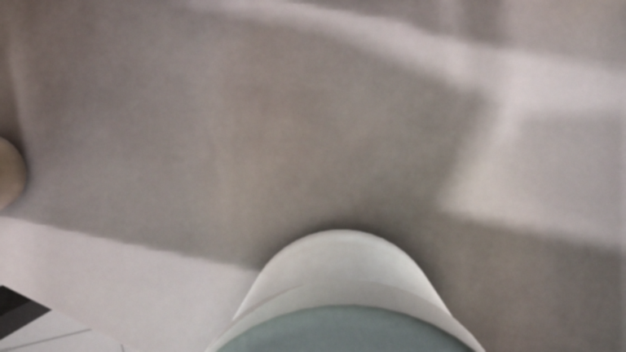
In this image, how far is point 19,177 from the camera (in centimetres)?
13.6

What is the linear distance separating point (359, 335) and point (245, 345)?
0.012 m

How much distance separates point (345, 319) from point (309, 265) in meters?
0.033

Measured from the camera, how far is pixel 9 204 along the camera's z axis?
13.8cm

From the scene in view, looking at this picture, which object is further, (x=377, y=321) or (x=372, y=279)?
(x=372, y=279)

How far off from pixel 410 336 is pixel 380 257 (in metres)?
0.042

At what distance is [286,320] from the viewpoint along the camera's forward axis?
0.068 m

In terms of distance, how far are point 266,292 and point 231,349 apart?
0.084ft

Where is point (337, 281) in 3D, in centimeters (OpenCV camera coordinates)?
(0.3, 1.3, 8.0)

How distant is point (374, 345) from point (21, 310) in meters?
0.844

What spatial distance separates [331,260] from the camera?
10.1 centimetres

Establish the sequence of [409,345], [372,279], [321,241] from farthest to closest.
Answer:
[321,241] > [372,279] > [409,345]

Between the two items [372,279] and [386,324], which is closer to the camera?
[386,324]

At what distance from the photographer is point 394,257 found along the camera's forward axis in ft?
0.375

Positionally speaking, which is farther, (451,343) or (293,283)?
(293,283)

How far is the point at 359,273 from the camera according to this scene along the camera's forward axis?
91mm

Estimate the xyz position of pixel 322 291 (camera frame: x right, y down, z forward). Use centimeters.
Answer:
(0.1, 1.3, 7.6)

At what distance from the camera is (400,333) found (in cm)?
6.7

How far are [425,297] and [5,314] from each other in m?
0.785

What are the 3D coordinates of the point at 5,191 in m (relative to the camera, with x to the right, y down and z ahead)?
(-0.060, 0.003, 0.131)

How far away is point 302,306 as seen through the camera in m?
0.070

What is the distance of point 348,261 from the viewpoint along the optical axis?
9.9 centimetres

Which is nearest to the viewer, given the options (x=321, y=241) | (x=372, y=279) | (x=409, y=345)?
(x=409, y=345)
